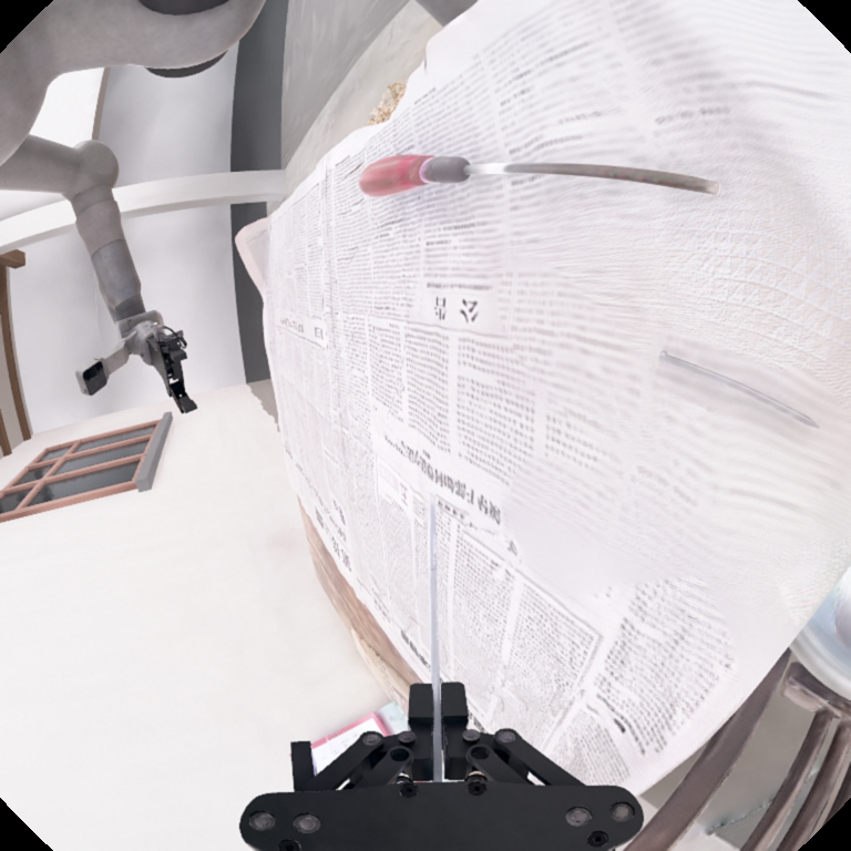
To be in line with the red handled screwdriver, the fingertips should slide 24 millimetres to the left.
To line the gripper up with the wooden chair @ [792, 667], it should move 337 millimetres to the right and 130 millimetres down.
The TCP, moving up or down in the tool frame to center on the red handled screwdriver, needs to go 228 millimetres up.
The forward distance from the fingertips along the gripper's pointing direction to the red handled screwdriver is 63 millimetres.
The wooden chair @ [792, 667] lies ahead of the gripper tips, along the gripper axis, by 73 millimetres.
